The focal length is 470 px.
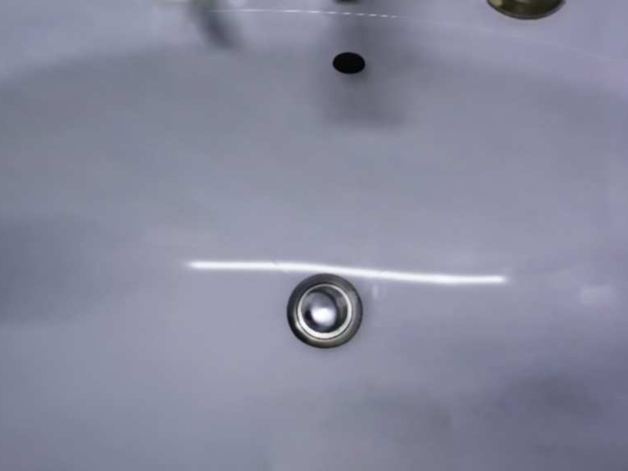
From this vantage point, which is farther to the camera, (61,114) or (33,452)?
(61,114)

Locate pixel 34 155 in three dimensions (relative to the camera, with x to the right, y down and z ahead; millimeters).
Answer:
(-202, -58, 349)

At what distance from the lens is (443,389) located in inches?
13.90

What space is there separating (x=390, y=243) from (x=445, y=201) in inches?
2.26

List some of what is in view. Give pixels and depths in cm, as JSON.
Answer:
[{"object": "chrome drain stopper", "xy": [325, 316], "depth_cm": 37.6}]

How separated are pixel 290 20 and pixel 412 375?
27.3cm

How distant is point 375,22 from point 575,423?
0.975ft

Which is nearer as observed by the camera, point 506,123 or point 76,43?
point 76,43

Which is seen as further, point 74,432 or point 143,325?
point 143,325

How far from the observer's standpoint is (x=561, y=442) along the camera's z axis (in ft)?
0.99

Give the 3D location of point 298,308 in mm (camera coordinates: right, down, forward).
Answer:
(-13, 61, 393)

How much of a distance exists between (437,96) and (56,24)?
25.8 centimetres

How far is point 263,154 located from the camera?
383 mm

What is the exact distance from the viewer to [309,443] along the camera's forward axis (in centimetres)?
32.8

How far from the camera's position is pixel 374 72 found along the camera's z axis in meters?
0.33

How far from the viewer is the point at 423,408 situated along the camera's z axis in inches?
13.61

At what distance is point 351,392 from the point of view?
1.183ft

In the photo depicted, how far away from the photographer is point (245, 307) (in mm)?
395
